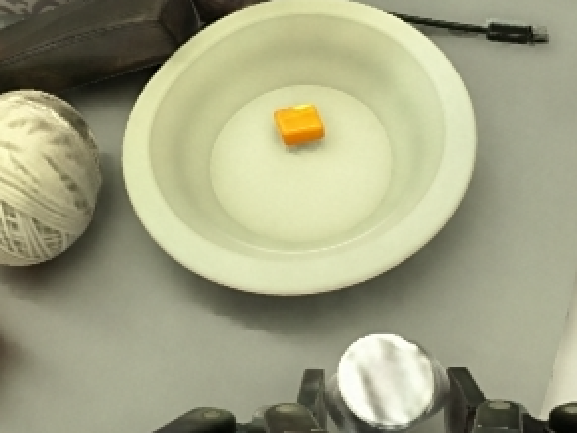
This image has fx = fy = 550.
The beige bowl seen at (227, 185) lies at roughly 267 millimetres from the camera.
The small orange block seen at (294, 128) lies at roughly 262 millimetres from the camera.
The spot at (112, 102) lies at roughly 301 millimetres from the camera.
The spot at (552, 360) lies at roughly 216 millimetres from the camera.
The spot at (484, 370) lies at roughly 219 millimetres from the camera.
The spot at (574, 144) lies at roughly 256 millimetres from the camera.
